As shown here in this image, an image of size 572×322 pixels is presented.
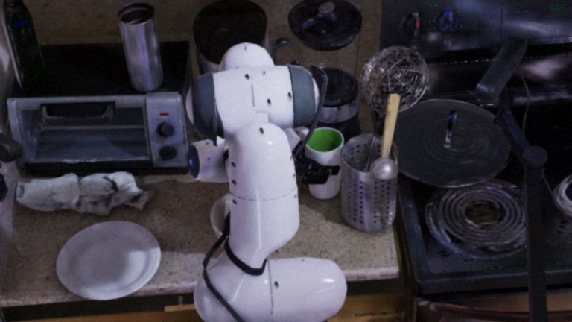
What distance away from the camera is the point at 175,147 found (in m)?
2.506

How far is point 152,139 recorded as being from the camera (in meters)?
2.496

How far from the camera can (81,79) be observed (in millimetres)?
2508

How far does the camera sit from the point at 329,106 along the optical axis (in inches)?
101.19

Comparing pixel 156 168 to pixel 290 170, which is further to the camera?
pixel 156 168

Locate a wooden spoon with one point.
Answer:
(394, 99)

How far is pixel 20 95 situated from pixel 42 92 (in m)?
0.049

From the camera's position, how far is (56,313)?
2.418m

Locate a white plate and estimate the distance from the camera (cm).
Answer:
(87,267), 237.0 cm

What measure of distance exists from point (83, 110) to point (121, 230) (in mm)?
276

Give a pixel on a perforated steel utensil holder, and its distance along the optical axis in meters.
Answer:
(368, 225), 2.399 meters

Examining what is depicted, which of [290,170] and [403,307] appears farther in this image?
[403,307]

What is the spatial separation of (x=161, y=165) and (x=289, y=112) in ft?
2.572

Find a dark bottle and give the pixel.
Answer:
[30, 71]

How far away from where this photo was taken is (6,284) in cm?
235.2

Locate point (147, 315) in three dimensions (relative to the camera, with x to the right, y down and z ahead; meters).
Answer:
(-0.300, 0.336, 2.439)

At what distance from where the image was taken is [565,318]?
223.9 centimetres

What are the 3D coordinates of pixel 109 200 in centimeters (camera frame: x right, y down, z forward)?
(-39.4, 8.7, 249.7)

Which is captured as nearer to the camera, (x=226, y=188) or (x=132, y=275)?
(x=132, y=275)

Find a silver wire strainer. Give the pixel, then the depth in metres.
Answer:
(361, 77), 2.402 metres

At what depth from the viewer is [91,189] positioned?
2.498 meters

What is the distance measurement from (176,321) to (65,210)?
352 mm
